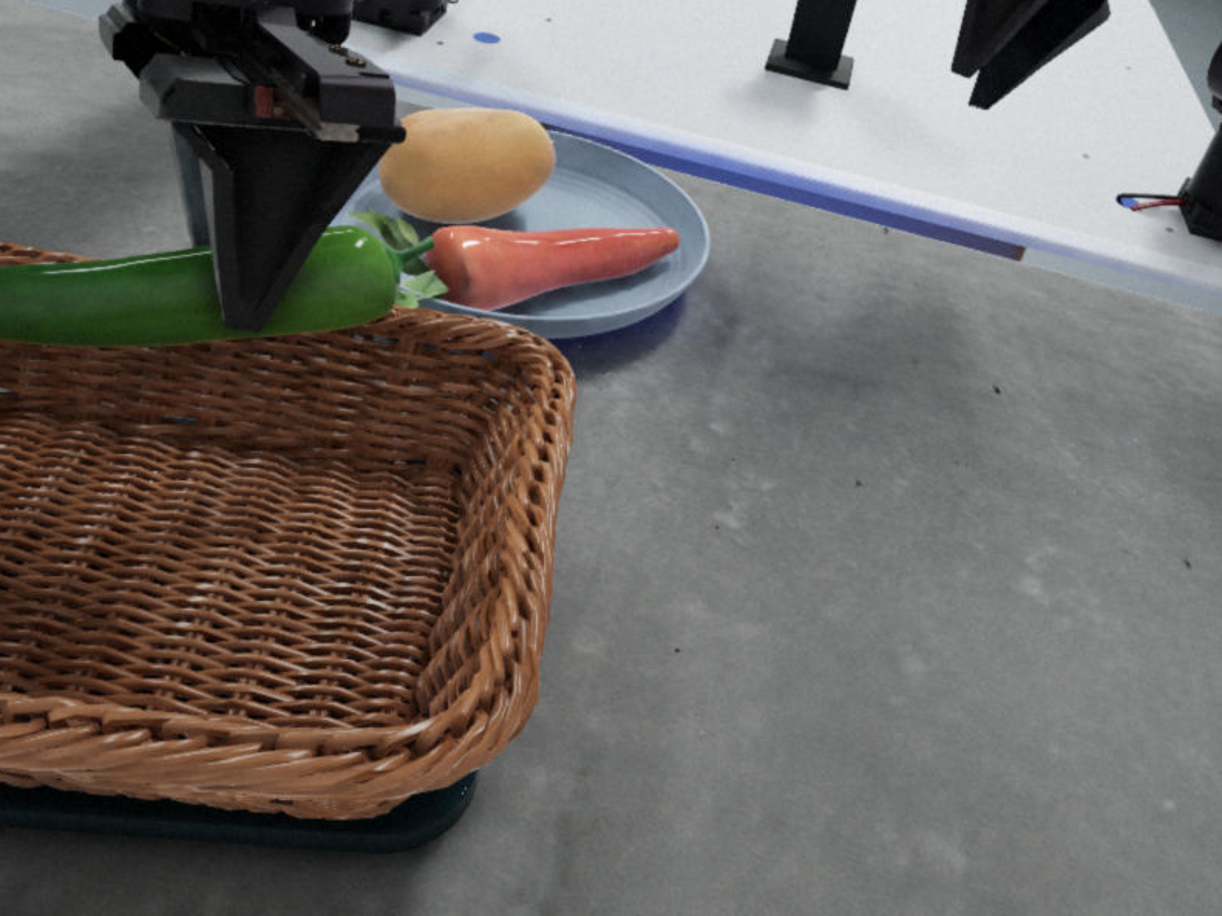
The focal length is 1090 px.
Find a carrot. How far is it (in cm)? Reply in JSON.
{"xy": [456, 272], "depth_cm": 48.5}
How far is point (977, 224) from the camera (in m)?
0.711
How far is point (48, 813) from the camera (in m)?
0.288
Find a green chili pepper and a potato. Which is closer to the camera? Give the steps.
Green chili pepper: pixel (87, 301), depth ≈ 31.2 cm
Potato: pixel (442, 145), depth ≈ 53.4 cm
Compare the depths: 31.2 < 53.4
Closer: green chili pepper
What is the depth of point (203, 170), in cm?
29.7
